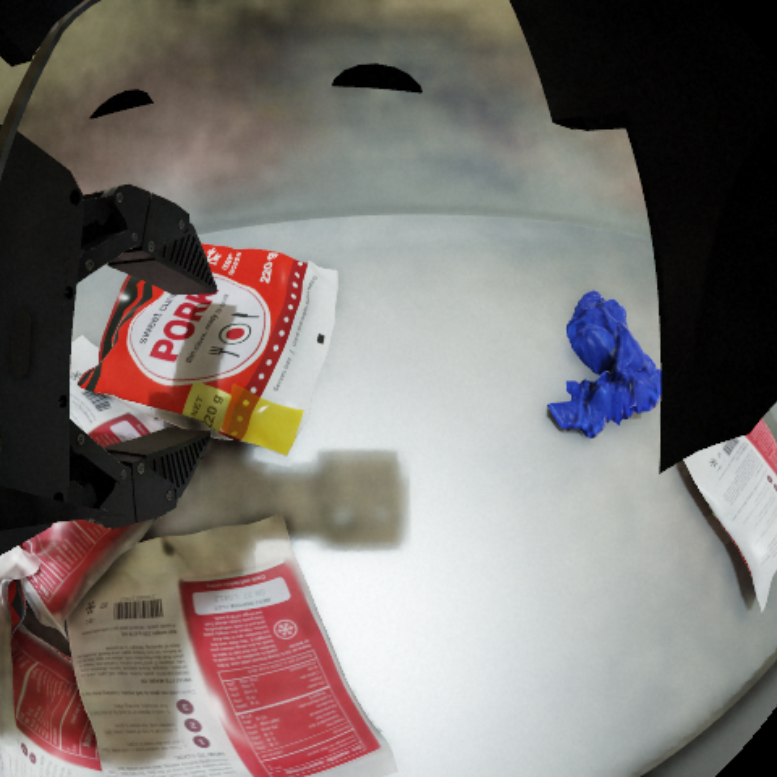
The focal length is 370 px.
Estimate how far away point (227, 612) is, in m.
0.149
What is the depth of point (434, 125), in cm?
22.0
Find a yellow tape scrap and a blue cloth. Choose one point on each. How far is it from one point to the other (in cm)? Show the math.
Yellow tape scrap: pixel (261, 428), depth ≈ 20.5 cm
Blue cloth: pixel (591, 410), depth ≈ 20.4 cm
Difference across the image ≈ 20.8 cm
Depth difference = 20.5 - 20.4 = 0.1 cm
Total distance = √(difference across the image² + depth difference²) = √(20.8² + 0.1²) = 20.8 cm
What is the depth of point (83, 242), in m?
0.095
